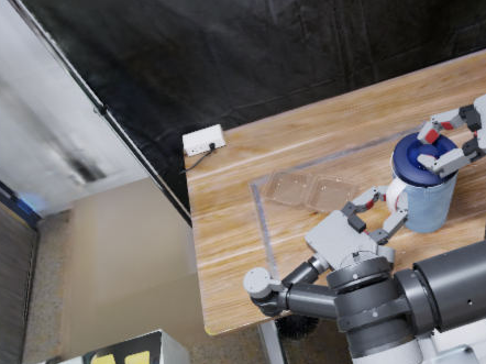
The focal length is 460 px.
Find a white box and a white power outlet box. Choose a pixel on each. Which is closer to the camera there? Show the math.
White box: at (125, 354), depth ≈ 181.3 cm
White power outlet box: at (208, 135), depth ≈ 159.3 cm
Depths: 159.3 < 181.3
Closer to the camera: white power outlet box
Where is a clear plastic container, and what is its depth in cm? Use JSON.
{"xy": [290, 183], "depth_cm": 147.1}
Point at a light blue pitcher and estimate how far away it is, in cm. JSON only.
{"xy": [424, 208], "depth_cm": 114.6}
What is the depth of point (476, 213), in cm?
129.4
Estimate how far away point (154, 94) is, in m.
1.450
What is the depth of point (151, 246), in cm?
249.0
